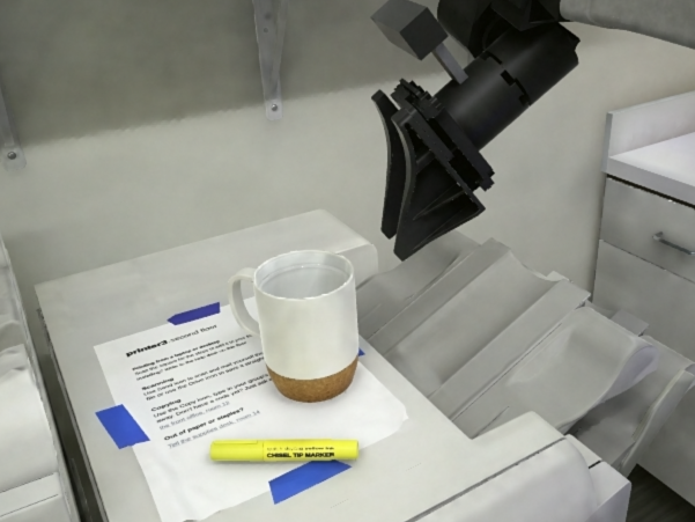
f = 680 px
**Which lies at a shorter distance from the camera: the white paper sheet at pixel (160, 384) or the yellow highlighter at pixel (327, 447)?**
the yellow highlighter

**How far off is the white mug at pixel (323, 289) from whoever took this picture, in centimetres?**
about 65.0 centimeters

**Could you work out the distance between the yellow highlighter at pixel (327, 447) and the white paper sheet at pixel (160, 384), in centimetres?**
about 19.8 centimeters

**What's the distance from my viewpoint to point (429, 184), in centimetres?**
about 52.3 centimeters

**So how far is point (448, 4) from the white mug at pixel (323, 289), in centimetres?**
about 27.8 centimeters

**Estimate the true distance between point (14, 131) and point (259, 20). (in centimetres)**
about 38.3 centimeters

